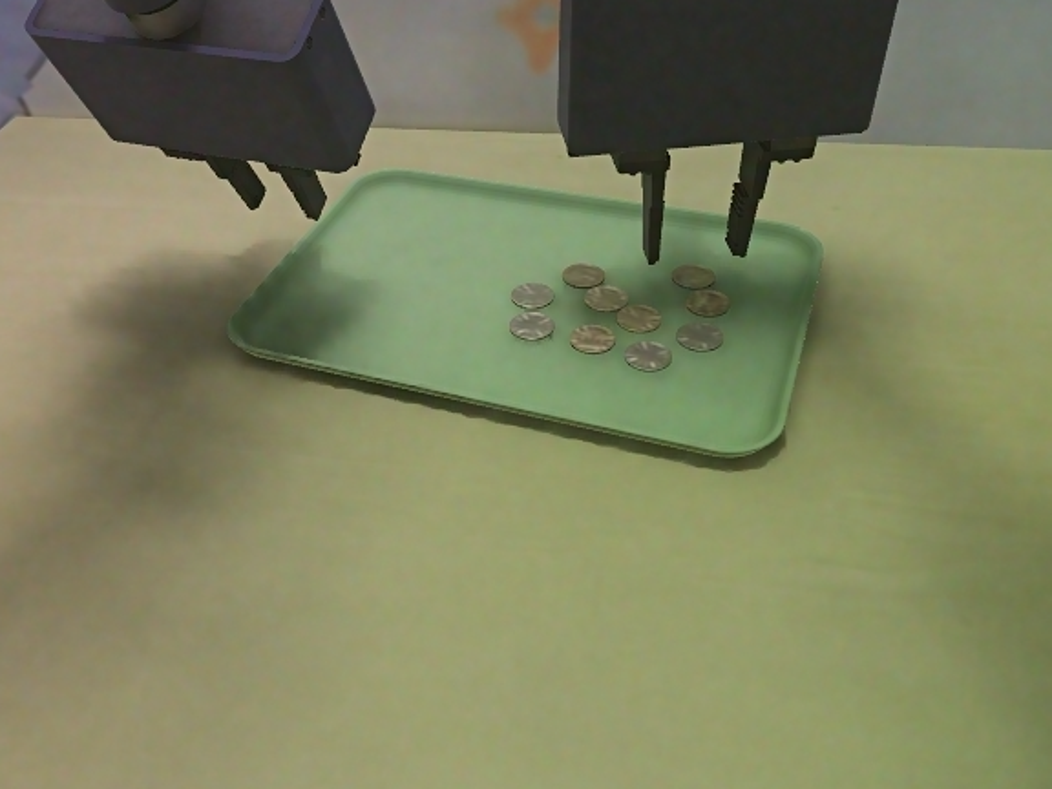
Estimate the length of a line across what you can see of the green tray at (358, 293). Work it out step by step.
Real size: about 29.7 cm
Edge pixels: (297, 241), (801, 350)
Apparent size = sqrt((801 - 297)^2 + (350 - 241)^2) = 516 px
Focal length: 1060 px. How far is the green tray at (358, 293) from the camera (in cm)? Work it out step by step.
Depth = focal length * real size / apparent size = 1060 * 29.7 / 516 = 61.0 cm
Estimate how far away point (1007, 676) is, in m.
0.388
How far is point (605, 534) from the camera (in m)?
0.454
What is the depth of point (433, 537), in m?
0.459
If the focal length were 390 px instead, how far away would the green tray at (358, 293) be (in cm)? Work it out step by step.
Depth = focal length * real size / apparent size = 390 * 29.7 / 516 = 22.4 cm
